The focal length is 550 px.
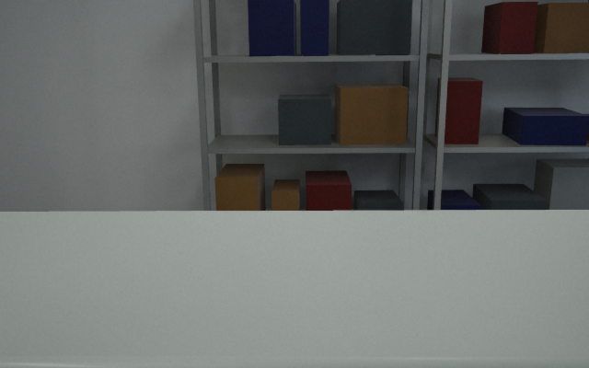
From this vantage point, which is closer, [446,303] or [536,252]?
[446,303]

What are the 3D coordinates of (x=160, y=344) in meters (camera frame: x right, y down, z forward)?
(-0.038, 0.046, 0.158)

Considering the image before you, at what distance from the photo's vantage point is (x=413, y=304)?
18.1 cm

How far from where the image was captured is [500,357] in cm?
15.0

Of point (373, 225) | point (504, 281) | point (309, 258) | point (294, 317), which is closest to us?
point (294, 317)

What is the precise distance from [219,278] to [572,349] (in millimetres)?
116

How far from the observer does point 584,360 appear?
0.149 metres

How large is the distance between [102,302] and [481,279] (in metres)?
0.133

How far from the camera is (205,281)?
20.0 centimetres

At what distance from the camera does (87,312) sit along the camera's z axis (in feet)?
0.584

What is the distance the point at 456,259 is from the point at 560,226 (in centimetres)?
7.0

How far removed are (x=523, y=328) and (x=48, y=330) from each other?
14.2 cm

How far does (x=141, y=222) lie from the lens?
10.53 inches

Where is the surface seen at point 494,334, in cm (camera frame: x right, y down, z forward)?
(5.9, 4.4, 16.2)

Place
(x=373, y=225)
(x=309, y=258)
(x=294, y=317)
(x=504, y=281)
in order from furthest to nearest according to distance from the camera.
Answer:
(x=373, y=225) > (x=309, y=258) > (x=504, y=281) > (x=294, y=317)

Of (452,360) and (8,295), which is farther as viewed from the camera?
(8,295)

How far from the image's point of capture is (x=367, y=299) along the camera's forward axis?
18.5 centimetres

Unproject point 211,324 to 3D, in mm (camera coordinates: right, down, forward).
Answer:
(-26, 43, 170)

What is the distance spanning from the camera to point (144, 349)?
0.512 feet

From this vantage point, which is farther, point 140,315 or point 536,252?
point 536,252

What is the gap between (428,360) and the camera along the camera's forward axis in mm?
150

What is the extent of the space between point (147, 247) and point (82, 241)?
0.105ft

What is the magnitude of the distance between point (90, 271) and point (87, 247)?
27 mm
